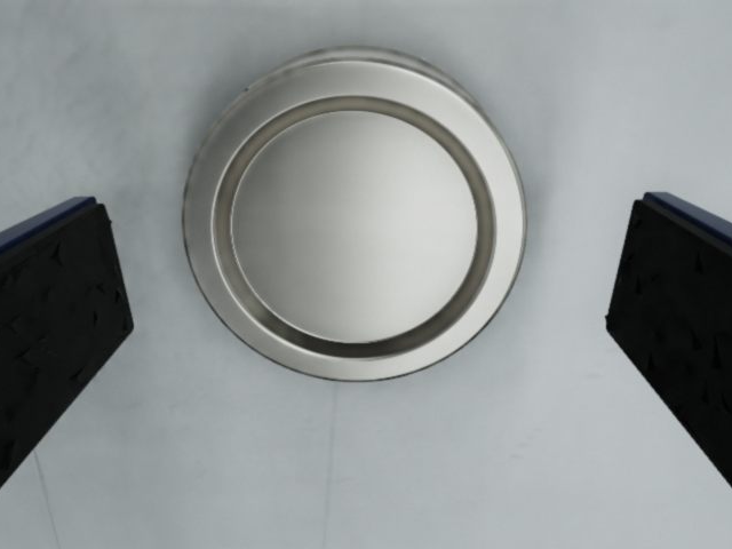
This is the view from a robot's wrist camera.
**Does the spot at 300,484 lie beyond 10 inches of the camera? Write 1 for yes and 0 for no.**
0

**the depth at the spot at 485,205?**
Roughly 3.9 inches

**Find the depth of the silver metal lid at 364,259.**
Roughly 4.2 inches

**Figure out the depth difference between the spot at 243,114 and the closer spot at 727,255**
Roughly 1.2 inches

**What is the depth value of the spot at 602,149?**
Roughly 4.4 inches

